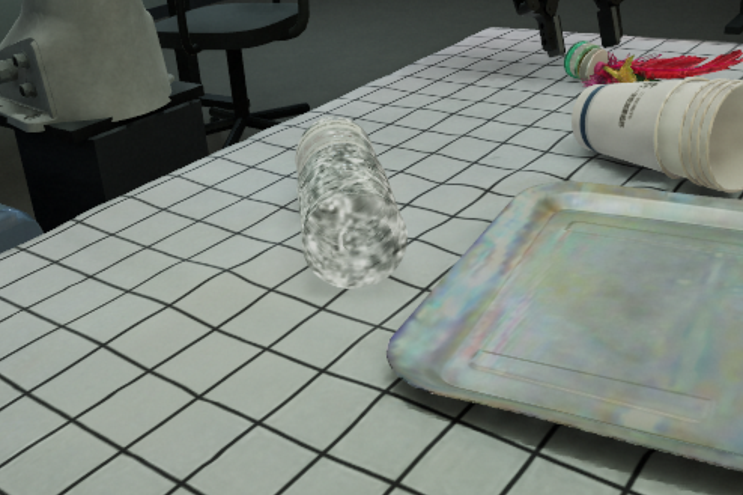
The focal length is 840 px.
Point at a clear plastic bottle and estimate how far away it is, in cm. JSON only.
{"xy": [328, 170], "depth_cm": 50.8}
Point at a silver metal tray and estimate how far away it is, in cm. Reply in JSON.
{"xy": [614, 348], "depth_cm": 40.7}
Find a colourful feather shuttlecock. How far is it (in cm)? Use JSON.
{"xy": [591, 56], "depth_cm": 81.9}
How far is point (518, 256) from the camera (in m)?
0.500
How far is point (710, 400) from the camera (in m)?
0.364
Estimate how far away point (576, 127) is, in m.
0.643
